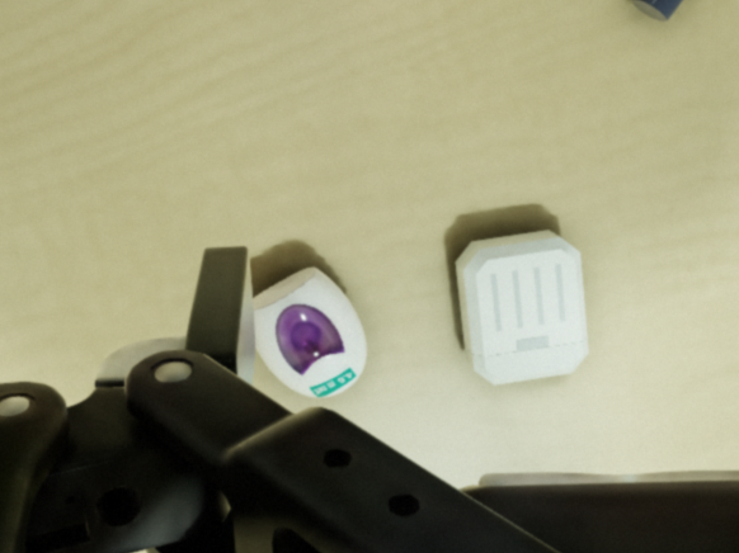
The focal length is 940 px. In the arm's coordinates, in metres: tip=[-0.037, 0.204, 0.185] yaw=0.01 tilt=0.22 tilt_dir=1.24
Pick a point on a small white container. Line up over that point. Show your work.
Small white container: pixel (288, 316)
Where the gripper would land: (359, 144)
Gap right in the image ≈ -0.030 m
Gap up in the image ≈ -0.059 m
Image right, in the arm's axes = (cos(yaw), sin(yaw)) = (cos(0.01), sin(0.01)) = (1.000, 0.010)
Image up, in the arm's axes = (-sin(yaw), cos(yaw)) = (-0.010, 1.000)
Move = gap right · image right + gap up · image up = -0.030 · (1.000, 0.010) + (-0.059) · (-0.010, 1.000) = (-0.029, -0.059) m
Goal = tip + move = (-0.037, 0.204) + (-0.029, -0.059) = (-0.066, 0.145) m
Length of the move = √((-0.029)² + (-0.059)²) = 0.066 m
Lined up already (within 0.02 m)? 0.066 ≥ 0.02, so no
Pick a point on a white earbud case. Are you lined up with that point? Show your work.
White earbud case: pixel (503, 286)
Where the gripper would land: (359, 144)
Gap right in the image ≈ 0.049 m
Gap up in the image ≈ -0.051 m
Image right, in the arm's axes = (cos(yaw), sin(yaw)) = (cos(0.01), sin(0.01)) = (1.000, 0.010)
Image up, in the arm's axes = (-sin(yaw), cos(yaw)) = (-0.010, 1.000)
Move = gap right · image right + gap up · image up = 0.049 · (1.000, 0.010) + (-0.051) · (-0.010, 1.000) = (0.050, -0.051) m
Goal = tip + move = (-0.037, 0.204) + (0.050, -0.051) = (0.013, 0.153) m
Length of the move = √(0.050² + (-0.051)²) = 0.071 m
Lined up (within 0.02 m)? 0.071 ≥ 0.02, so no
